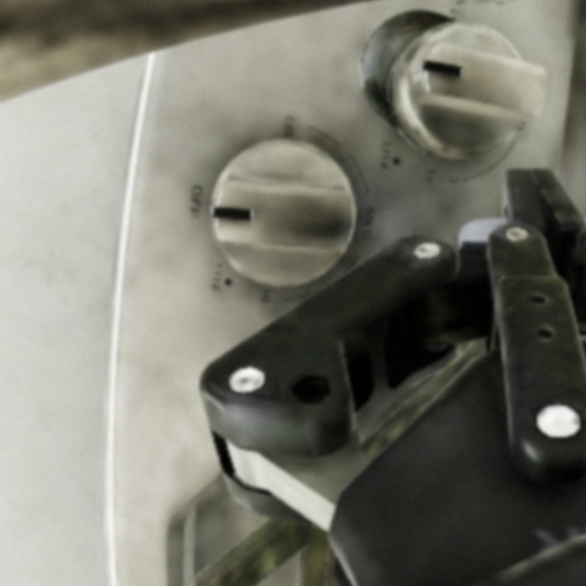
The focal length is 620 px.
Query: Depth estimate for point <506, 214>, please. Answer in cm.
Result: 13.9
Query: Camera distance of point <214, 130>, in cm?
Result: 19.4
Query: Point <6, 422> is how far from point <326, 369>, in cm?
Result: 16.8
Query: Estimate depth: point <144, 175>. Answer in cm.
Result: 19.6
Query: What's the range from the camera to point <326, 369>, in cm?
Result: 9.3
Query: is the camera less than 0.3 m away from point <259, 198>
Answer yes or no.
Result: Yes.
